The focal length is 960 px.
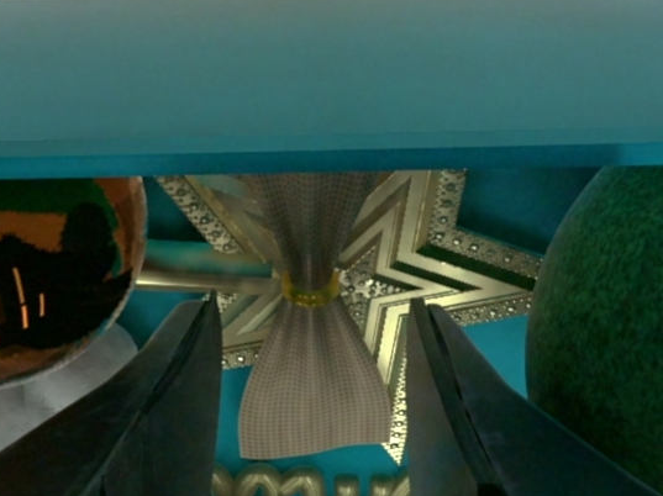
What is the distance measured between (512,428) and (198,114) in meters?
0.04

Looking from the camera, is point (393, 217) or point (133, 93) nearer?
point (133, 93)

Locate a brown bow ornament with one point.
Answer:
[282,410]

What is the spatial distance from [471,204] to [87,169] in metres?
0.08

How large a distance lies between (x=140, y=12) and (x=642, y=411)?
0.08 meters

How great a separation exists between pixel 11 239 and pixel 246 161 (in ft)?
0.13

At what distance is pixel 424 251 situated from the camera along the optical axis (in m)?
0.16

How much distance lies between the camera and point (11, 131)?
93mm

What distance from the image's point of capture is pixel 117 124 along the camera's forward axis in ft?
0.31

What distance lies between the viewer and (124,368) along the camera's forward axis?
0.11 metres

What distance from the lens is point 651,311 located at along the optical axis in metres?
0.10

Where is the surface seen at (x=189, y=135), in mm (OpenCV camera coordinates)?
(-14, -11, 91)

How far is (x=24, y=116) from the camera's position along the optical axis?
0.313 feet

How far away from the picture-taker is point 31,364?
12.1cm

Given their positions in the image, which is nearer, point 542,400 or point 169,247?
point 542,400

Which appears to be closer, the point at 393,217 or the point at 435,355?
the point at 435,355

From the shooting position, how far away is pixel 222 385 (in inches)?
7.07

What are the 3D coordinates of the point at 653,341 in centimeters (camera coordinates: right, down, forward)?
(3.4, 1.0, 10.2)
